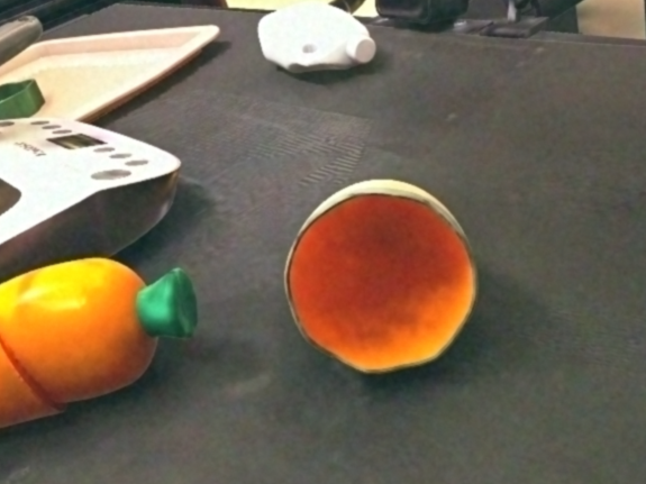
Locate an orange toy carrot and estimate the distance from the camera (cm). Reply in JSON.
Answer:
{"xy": [80, 349], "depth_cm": 19.3}

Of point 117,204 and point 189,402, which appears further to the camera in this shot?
point 117,204

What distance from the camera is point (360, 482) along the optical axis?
163mm

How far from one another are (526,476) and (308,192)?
0.497 ft

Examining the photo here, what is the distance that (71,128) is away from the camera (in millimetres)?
344

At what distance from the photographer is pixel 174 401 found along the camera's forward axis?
20.2cm

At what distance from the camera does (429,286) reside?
0.207 metres

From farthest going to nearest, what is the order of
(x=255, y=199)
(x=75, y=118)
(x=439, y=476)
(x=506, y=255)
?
1. (x=75, y=118)
2. (x=255, y=199)
3. (x=506, y=255)
4. (x=439, y=476)

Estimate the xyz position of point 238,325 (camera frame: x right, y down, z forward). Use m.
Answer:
(-0.024, 0.024, 0.223)

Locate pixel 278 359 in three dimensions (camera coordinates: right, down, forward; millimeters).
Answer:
(-12, 31, 205)

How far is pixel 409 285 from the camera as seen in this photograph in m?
0.213

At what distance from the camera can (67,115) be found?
0.408 metres

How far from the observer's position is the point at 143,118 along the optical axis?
1.343ft

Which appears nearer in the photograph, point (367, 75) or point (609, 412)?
point (609, 412)

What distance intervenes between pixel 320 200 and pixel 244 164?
0.191 ft

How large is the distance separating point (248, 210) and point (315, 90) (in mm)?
111

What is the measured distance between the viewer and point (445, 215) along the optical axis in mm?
170

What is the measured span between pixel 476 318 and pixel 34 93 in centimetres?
35.7
